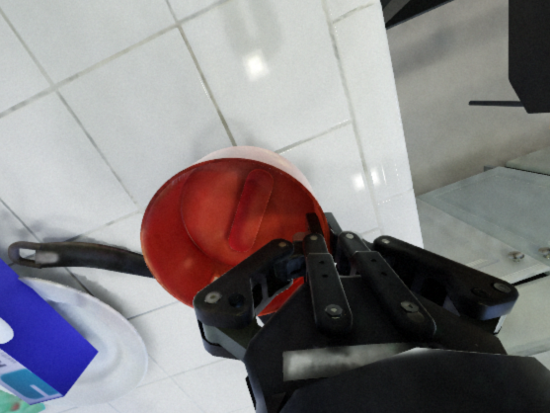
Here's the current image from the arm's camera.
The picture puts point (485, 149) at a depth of 1.09 meters.
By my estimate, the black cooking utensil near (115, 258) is 0.23 meters from the camera.
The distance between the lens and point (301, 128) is 0.20 meters.
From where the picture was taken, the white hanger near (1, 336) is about 0.17 meters away.
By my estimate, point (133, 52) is 0.18 meters from the camera.
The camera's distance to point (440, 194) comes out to 1.01 meters.
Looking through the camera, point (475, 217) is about 0.78 meters away.
